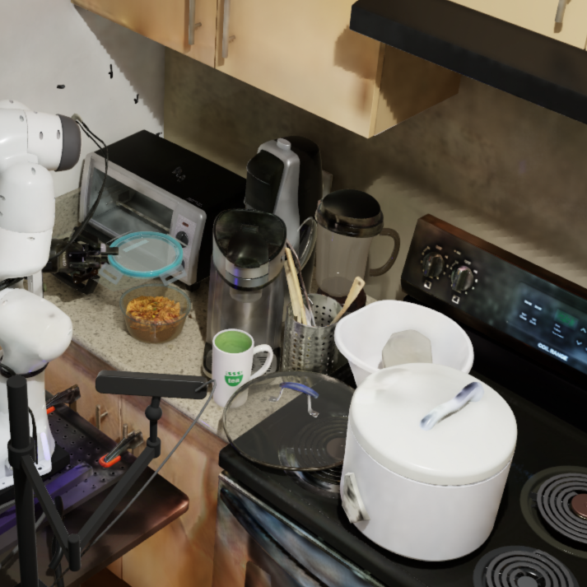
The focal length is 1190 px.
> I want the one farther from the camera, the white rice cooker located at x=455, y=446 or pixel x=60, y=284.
Between the white rice cooker located at x=455, y=446 and pixel x=60, y=284, the object deeper in the scene is pixel x=60, y=284.
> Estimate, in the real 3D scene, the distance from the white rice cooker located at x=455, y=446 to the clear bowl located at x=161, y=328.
The distance of the white rice cooker located at x=455, y=446 from the clear bowl located at x=161, y=328 is about 0.84 meters.
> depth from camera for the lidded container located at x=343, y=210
The distance from the camera to the lidded container located at x=343, y=210 is 2.43 meters.
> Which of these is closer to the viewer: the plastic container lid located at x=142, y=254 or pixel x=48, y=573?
Depth-wise, of the plastic container lid located at x=142, y=254 and pixel x=48, y=573, the nearer is pixel x=48, y=573.
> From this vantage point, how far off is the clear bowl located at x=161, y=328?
The photo places the clear bowl located at x=161, y=328 at a depth of 2.58 meters.
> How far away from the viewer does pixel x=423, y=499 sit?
The camera sees pixel x=423, y=499 at a depth of 1.97 meters.
